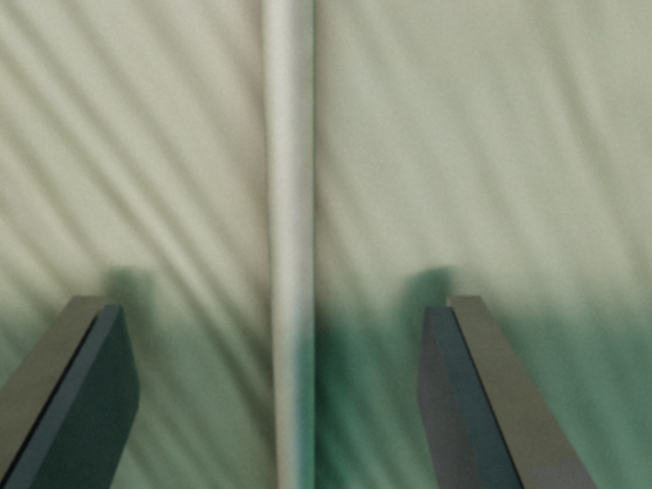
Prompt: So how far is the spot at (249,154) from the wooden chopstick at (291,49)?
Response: ~1.7 cm

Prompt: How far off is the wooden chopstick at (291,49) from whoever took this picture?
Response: ~6.9 cm

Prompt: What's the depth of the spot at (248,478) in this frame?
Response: ~10.7 cm

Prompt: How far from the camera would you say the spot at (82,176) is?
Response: ~8.2 cm

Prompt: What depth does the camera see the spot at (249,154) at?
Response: ~8.1 cm

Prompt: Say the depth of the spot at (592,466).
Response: ~10.8 cm

